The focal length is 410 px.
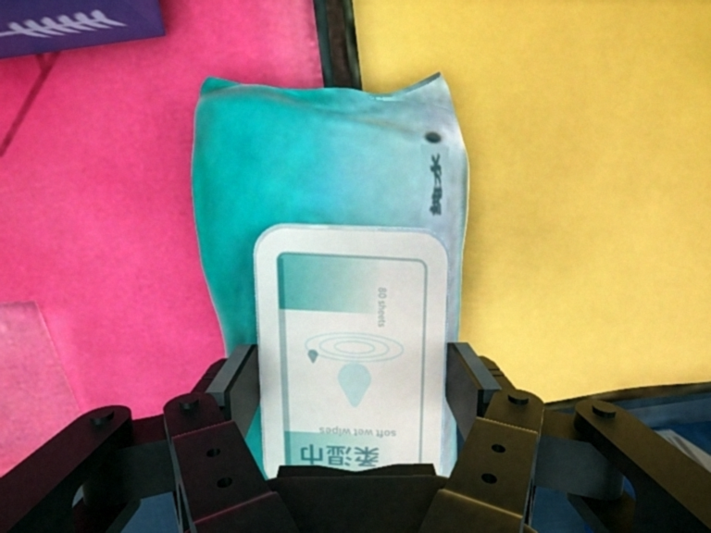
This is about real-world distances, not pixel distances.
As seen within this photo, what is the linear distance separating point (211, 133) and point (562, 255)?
149 mm

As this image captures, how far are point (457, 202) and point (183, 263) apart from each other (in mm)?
116

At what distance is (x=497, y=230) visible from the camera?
17.7 cm

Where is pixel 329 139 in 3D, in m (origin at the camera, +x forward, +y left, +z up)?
(0.136, 0.009, 0.042)

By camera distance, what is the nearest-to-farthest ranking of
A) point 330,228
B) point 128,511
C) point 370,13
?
point 128,511 < point 330,228 < point 370,13

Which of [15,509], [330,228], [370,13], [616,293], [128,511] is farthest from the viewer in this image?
[616,293]

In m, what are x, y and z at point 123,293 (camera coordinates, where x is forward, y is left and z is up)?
(0.179, 0.100, -0.012)

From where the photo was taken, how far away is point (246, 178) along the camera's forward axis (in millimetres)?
140

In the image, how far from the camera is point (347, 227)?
0.138 metres

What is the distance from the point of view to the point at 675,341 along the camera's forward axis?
7.37 inches

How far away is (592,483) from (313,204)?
0.109 m

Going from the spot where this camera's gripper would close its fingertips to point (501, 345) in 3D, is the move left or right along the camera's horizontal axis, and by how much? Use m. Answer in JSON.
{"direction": "right", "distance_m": 0.066}

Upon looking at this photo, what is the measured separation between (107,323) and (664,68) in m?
0.255

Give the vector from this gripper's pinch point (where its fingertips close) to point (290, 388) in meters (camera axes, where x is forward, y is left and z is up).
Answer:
(-0.002, 0.022, -0.006)

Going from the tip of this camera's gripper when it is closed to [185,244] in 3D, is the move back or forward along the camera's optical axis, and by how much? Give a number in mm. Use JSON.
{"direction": "forward", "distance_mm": 27}

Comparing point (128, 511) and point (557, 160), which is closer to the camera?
point (128, 511)

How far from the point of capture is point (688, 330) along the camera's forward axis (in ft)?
0.612

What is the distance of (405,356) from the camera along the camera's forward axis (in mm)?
146

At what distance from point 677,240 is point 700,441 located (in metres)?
0.090

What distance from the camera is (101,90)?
6.47 inches

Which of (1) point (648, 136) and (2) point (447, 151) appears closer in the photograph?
(2) point (447, 151)

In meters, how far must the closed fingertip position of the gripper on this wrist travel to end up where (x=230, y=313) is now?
0.049

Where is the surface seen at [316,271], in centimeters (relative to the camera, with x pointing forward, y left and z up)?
(13.9, 1.3, -0.2)

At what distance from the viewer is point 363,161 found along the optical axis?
137mm

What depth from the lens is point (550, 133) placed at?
17.0cm

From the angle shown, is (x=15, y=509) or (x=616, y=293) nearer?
(x=15, y=509)

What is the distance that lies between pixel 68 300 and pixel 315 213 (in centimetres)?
12.1
